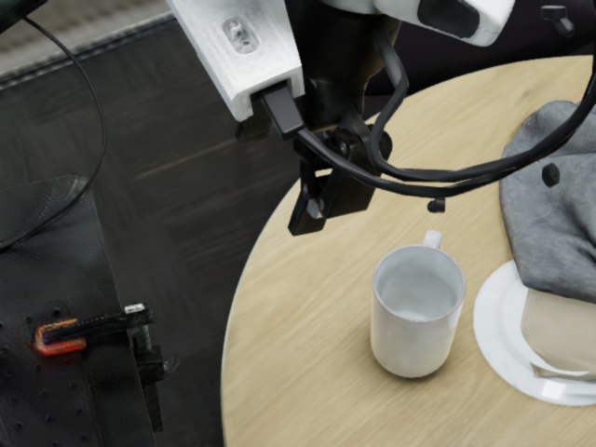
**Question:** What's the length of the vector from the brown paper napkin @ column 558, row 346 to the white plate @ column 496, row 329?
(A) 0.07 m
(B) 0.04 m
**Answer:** A

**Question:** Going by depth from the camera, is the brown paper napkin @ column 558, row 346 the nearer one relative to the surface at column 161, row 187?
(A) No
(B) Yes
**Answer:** B

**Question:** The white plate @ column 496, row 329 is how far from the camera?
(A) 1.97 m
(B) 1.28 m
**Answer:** B

